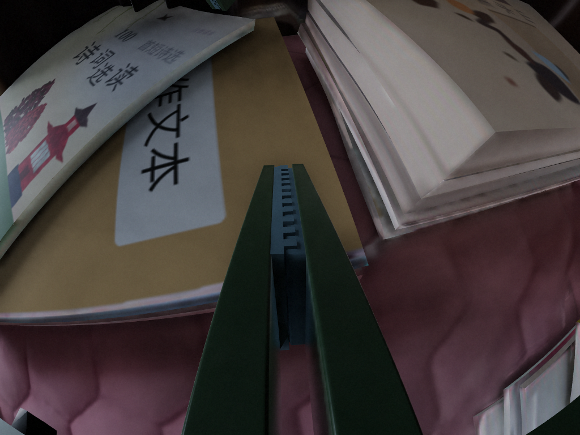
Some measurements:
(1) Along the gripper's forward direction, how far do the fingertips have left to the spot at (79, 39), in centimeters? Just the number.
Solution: 14.5
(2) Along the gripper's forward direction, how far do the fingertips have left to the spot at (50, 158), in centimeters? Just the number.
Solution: 3.9
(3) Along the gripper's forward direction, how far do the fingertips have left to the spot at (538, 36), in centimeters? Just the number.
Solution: 4.5
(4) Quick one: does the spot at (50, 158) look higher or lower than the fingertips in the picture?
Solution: higher
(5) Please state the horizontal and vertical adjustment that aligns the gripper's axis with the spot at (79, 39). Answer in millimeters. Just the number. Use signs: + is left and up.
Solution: [188, 109]
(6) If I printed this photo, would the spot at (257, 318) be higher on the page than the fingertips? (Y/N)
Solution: N
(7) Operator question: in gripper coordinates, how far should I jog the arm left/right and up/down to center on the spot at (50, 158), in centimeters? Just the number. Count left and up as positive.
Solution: [13.2, 1.5]
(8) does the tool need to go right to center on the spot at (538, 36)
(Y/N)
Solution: Y
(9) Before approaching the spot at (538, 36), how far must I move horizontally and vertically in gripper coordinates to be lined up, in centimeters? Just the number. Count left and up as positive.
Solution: [-15.7, 9.3]
